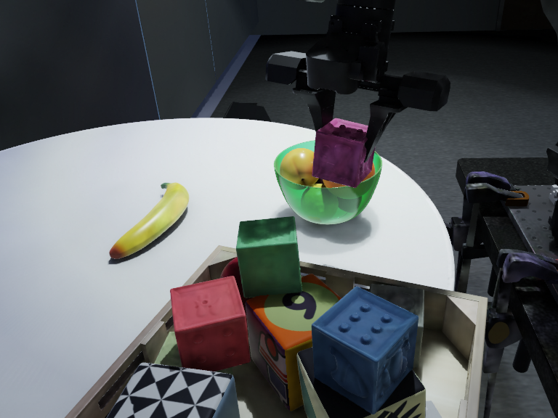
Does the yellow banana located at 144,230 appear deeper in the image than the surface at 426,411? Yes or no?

yes

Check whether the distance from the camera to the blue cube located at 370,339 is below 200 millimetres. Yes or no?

no

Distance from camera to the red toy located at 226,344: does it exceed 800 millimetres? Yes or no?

no

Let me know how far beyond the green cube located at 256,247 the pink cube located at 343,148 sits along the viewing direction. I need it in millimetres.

82

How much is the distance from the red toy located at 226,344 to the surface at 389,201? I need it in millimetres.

417

